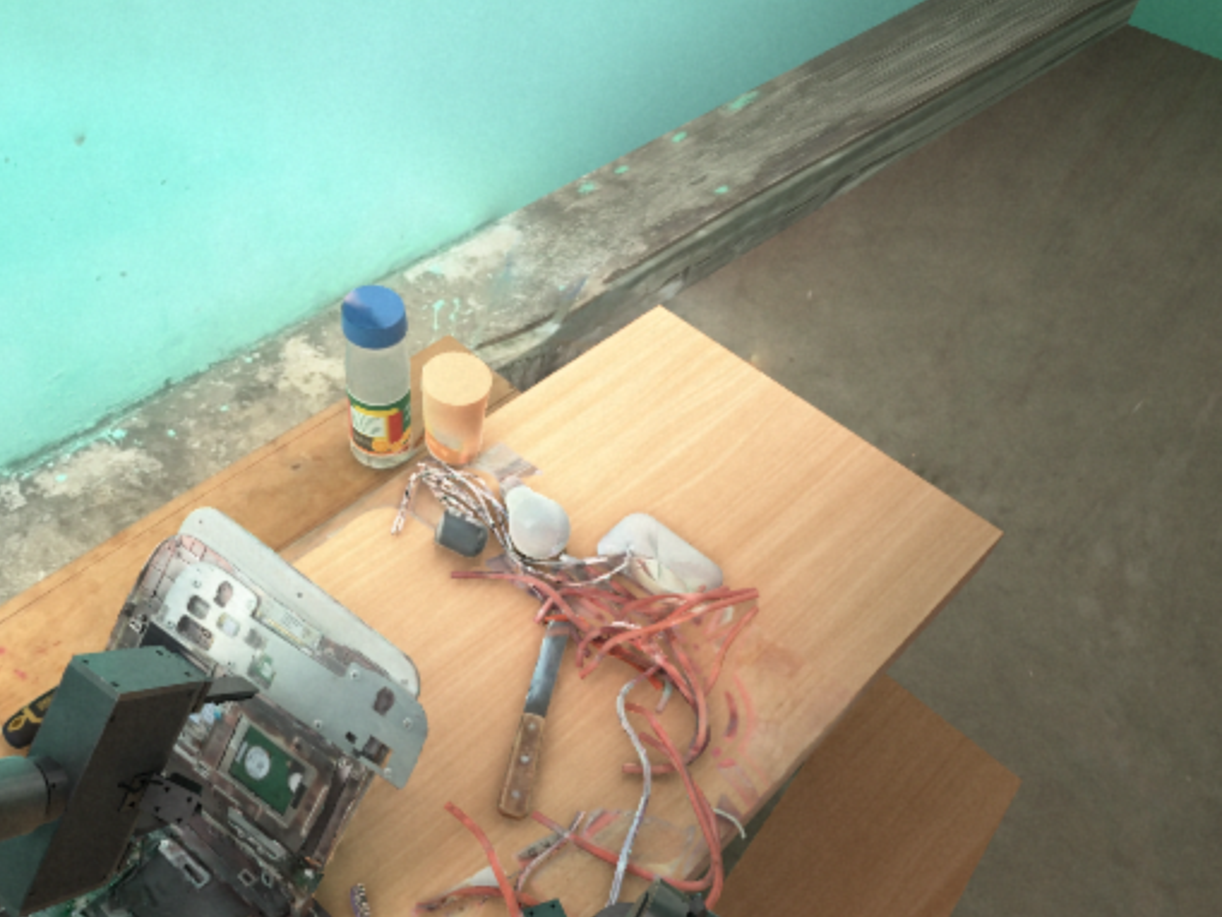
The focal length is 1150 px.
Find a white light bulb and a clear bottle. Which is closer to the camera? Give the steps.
White light bulb: pixel (543, 519), depth ≈ 108.9 cm
Clear bottle: pixel (390, 445), depth ≈ 157.4 cm
Comparison: 108.9 < 157.4
Closer: white light bulb
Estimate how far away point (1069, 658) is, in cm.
196.1
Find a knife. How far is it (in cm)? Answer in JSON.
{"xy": [558, 632], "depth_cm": 107.1}
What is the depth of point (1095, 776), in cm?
182.9
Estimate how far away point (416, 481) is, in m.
1.176
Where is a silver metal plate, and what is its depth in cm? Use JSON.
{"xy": [308, 694], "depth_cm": 86.5}
